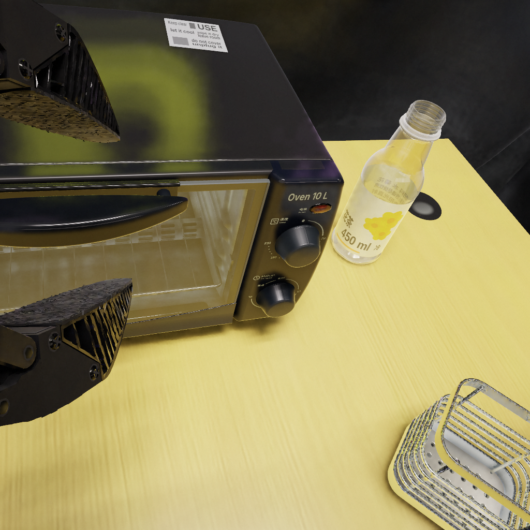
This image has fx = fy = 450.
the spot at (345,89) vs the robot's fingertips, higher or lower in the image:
higher
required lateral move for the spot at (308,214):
right
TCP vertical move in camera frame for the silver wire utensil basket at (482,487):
down
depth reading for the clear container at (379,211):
48.1 cm
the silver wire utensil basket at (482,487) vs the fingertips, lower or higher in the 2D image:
lower
